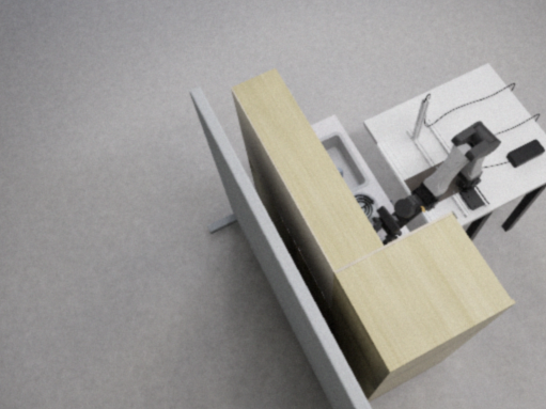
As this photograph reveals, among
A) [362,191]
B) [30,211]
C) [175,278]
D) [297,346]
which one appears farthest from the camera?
[30,211]

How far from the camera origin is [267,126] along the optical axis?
1775mm

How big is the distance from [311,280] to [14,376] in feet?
4.69

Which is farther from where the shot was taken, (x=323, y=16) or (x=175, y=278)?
(x=323, y=16)

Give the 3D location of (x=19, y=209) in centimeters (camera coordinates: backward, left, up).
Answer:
(-291.7, 124.9, -2.6)

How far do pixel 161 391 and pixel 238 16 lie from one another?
6.760 ft

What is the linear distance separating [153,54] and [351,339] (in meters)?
2.09

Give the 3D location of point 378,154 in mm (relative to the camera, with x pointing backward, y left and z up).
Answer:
(-2889, -534, 253)

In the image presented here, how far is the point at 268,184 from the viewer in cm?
204.0

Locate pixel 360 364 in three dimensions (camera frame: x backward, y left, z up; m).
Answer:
(-1.913, -0.291, -0.532)

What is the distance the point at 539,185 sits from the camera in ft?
6.75

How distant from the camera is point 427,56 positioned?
122.26 inches

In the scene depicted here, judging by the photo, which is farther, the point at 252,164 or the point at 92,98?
the point at 92,98

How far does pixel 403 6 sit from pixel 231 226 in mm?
1622

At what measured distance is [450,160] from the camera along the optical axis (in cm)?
172.3

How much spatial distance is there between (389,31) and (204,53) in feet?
3.41

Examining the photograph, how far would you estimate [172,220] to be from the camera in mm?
2831

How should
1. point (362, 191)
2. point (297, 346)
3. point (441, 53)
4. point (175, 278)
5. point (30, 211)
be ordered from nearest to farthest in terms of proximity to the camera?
point (362, 191), point (297, 346), point (175, 278), point (30, 211), point (441, 53)

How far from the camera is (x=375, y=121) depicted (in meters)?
2.21

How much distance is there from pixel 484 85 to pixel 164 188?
1577 millimetres

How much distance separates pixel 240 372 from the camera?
2519 millimetres

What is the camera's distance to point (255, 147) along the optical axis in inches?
75.75
